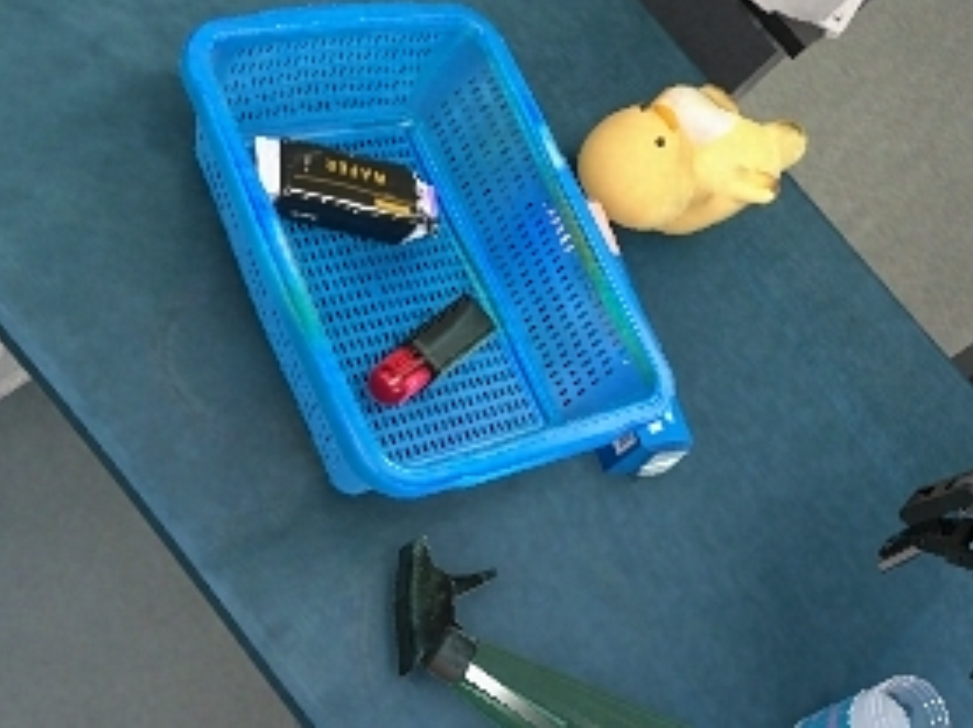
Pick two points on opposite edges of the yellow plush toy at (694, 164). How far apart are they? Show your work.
True size ≈ 11.6 cm
Opposite edges: (666, 91), (717, 222)
Size in the image = √((717 − 666)² + (222 − 91)²) = 141 px
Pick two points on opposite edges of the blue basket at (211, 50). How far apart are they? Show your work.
True size ≈ 34.8 cm
Opposite edges: (317, 7), (520, 468)
Size in the image = √((520 − 317)² + (468 − 7)²) = 504 px
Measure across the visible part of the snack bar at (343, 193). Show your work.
True size ≈ 5.5 cm
Opposite edges: (335, 230), (353, 154)
Size in the image = √((353 − 335)² + (230 − 154)²) = 78 px
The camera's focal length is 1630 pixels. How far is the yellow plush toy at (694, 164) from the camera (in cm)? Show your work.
Distance from the camera = focal length × true size ÷ size in the image = 1630 × 11.6 ÷ 141 = 134.1 cm
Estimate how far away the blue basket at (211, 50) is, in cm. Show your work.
Distance from the camera = focal length × true size ÷ size in the image = 1630 × 34.8 ÷ 504 = 112.5 cm
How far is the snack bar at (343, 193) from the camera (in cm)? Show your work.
Distance from the camera = focal length × true size ÷ size in the image = 1630 × 5.5 ÷ 78 = 114.9 cm
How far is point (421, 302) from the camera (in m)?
1.173
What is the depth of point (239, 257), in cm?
109.9
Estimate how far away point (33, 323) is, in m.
1.013
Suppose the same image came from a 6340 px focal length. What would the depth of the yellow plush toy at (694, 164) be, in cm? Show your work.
Distance from the camera = focal length × true size ÷ size in the image = 6340 × 11.6 ÷ 141 = 521.6 cm
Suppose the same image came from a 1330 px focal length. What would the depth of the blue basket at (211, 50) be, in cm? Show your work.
Distance from the camera = focal length × true size ÷ size in the image = 1330 × 34.8 ÷ 504 = 91.8 cm
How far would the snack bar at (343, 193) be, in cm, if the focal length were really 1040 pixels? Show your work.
Distance from the camera = focal length × true size ÷ size in the image = 1040 × 5.5 ÷ 78 = 73.3 cm
